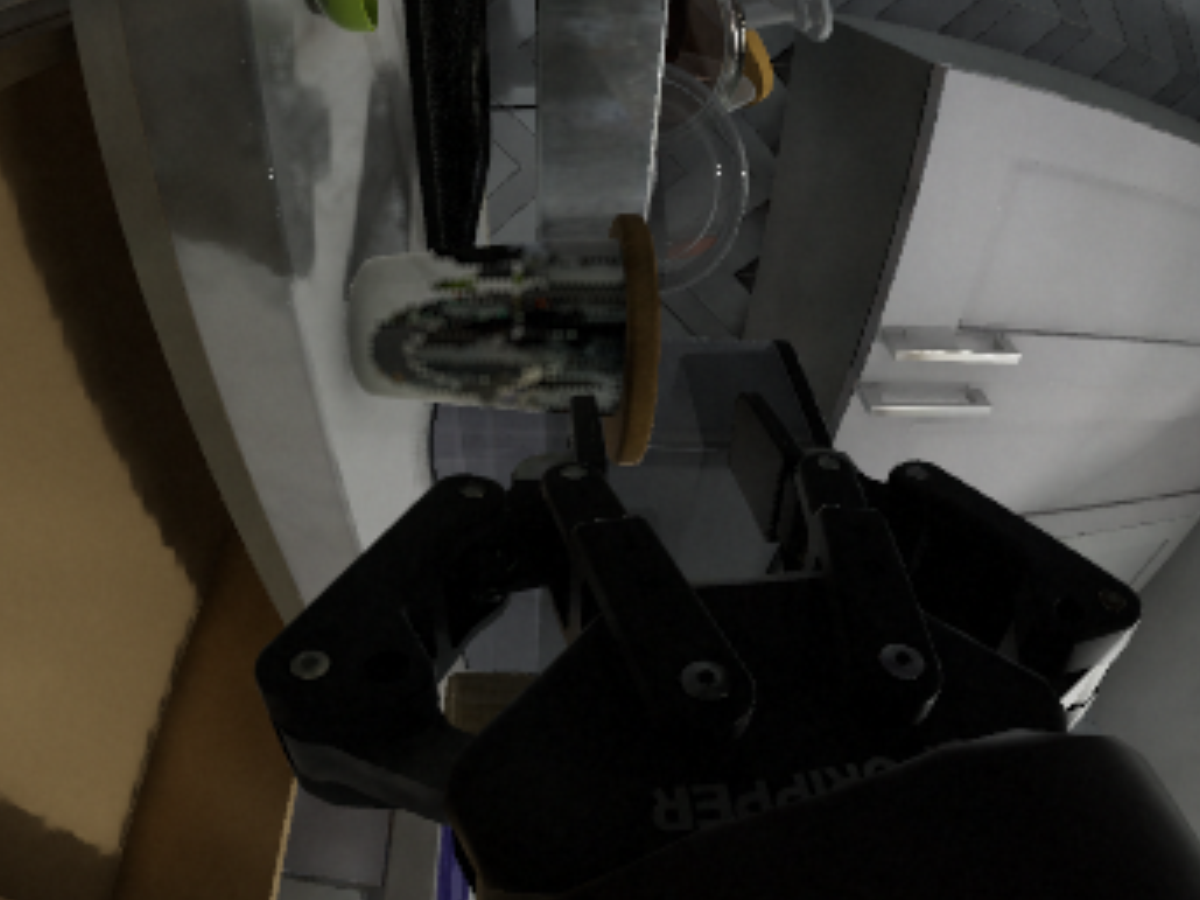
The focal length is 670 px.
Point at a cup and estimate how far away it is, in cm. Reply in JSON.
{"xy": [421, 316], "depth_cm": 22.3}
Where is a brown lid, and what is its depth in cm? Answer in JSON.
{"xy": [645, 302], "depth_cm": 21.0}
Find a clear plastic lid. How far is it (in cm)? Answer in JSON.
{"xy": [697, 117], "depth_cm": 32.5}
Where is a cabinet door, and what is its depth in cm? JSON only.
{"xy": [1093, 253], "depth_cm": 46.9}
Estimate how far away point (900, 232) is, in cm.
47.9
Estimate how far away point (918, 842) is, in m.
0.029
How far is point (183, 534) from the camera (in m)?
0.477
